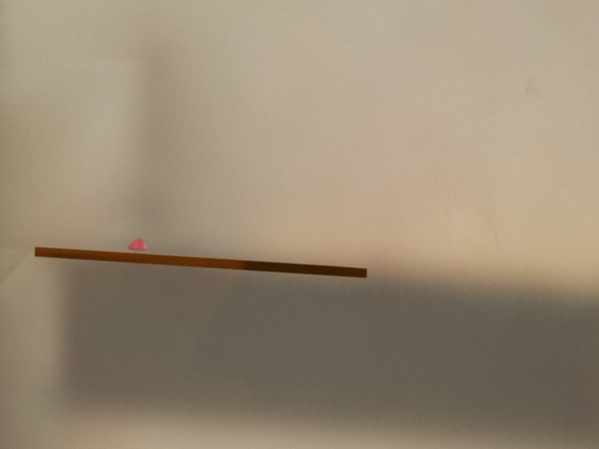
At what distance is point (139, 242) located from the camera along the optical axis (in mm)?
3624

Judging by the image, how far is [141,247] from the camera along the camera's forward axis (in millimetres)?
3624

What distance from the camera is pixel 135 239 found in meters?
3.627
